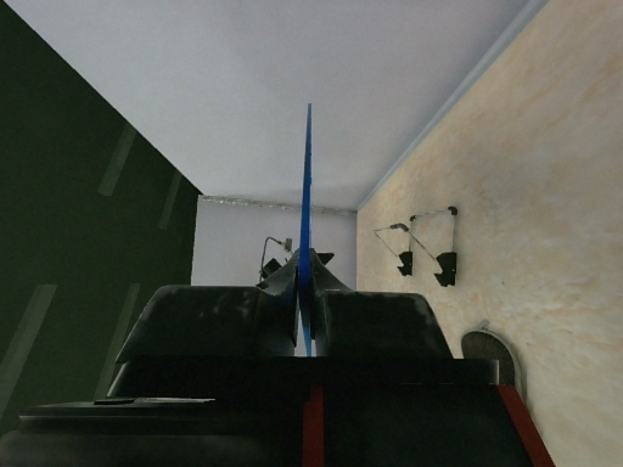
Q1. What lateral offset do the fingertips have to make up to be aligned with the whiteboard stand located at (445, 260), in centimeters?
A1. right by 28 cm

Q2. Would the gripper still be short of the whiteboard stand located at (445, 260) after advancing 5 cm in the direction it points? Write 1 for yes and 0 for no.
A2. 1

